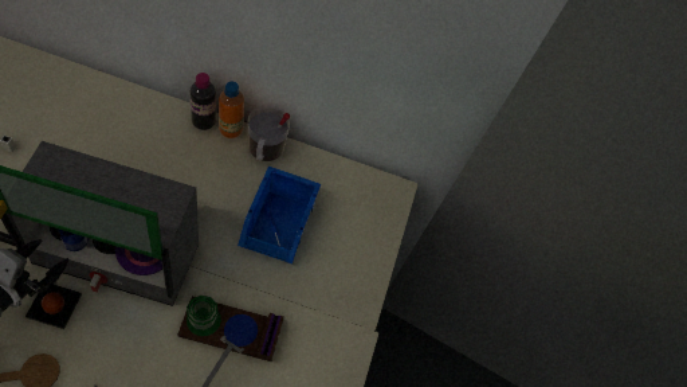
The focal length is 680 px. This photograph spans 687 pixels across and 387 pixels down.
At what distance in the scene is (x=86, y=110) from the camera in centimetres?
157.5

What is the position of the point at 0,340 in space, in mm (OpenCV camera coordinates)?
(-643, 276, 1280)

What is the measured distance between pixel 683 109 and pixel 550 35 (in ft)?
0.839

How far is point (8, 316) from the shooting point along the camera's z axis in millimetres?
1306

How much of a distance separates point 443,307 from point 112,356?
105.9cm

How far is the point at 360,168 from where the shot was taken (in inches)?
63.53

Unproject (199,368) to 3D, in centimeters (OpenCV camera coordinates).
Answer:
(-27.7, 33.7, 131.2)

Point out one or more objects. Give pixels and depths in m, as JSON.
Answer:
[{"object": "slab", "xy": [48, 320], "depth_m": 1.304}, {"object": "clear mug", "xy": [275, 137], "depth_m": 1.532}, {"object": "oven", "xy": [109, 214], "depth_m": 1.083}, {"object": "paddle", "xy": [36, 375], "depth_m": 1.254}, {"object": "dark drink bottle", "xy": [205, 101], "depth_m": 1.506}, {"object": "blue bin", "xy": [294, 206], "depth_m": 1.529}]

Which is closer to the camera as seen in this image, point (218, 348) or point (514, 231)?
point (218, 348)

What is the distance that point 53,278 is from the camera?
1222 mm

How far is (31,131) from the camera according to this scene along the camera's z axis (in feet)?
5.002

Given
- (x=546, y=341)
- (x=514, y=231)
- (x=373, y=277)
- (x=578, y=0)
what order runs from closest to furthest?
(x=578, y=0)
(x=373, y=277)
(x=514, y=231)
(x=546, y=341)

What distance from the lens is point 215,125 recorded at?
161.1 centimetres

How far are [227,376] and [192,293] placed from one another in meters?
0.187

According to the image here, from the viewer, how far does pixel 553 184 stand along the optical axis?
1.444 m

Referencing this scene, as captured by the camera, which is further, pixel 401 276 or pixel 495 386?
pixel 495 386

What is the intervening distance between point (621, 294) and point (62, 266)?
1.221 m

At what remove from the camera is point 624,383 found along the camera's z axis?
1.867m
